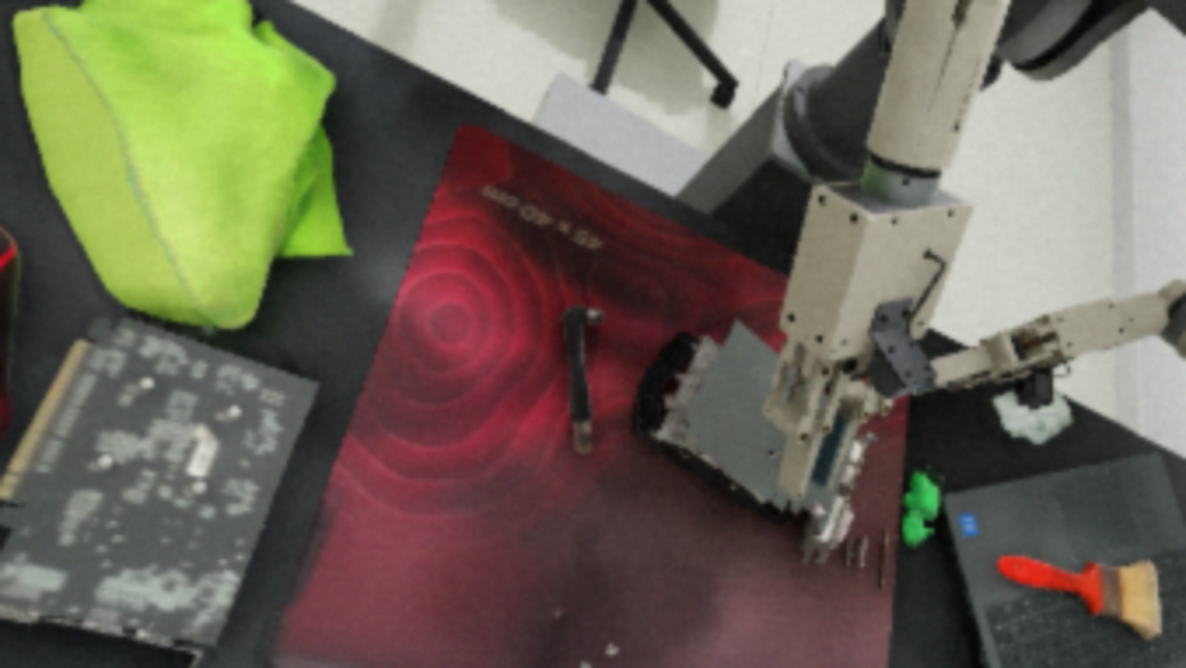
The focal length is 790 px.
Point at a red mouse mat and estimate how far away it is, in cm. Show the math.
Position in the image: (722, 652)
Opposite edges: (361, 397), (891, 594)
Span in the image = √((891 - 361)² + (594 - 397)²) = 565 px
Actual span ≈ 43.6 cm
Depth = focal length · actual span / span in the image = 790 · 43.6 / 565 = 61.0 cm
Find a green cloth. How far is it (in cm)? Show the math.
Position in the image: (215, 110)
Opposite edges: (51, 185), (300, 51)
Span in the image = √((300 - 51)² + (185 - 51)²) = 283 px
Actual span ≈ 16.7 cm
Depth = focal length · actual span / span in the image = 790 · 16.7 / 283 = 46.6 cm
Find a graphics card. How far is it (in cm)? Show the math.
Position in the image: (138, 477)
Opposite edges: (58, 621), (177, 322)
Span in the image = √((177 - 58)² + (621 - 322)²) = 322 px
Actual span ≈ 17.3 cm
Depth = focal length · actual span / span in the image = 790 · 17.3 / 322 = 42.4 cm
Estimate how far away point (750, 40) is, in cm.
185.8
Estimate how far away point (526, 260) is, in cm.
57.6
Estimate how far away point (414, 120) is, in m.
0.564
